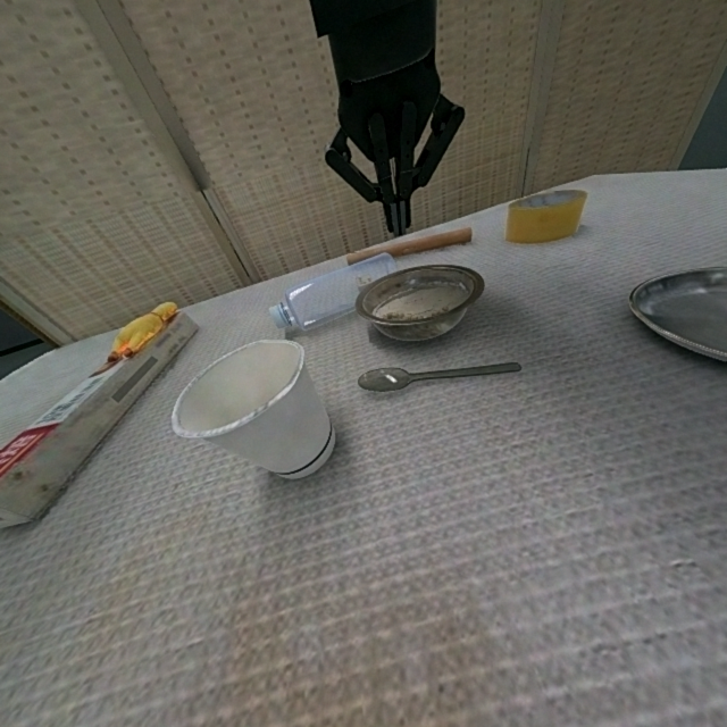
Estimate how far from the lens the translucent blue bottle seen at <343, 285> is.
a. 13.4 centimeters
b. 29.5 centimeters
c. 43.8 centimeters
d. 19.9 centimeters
b. 29.5 centimeters
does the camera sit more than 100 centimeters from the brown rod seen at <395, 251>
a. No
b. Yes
a. No
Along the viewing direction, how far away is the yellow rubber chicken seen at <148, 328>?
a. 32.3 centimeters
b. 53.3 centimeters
a. 32.3 centimeters
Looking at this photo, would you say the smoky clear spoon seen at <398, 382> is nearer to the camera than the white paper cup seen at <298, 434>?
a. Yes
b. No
b. No
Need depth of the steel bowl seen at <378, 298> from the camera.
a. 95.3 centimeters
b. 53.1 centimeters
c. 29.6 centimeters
c. 29.6 centimeters
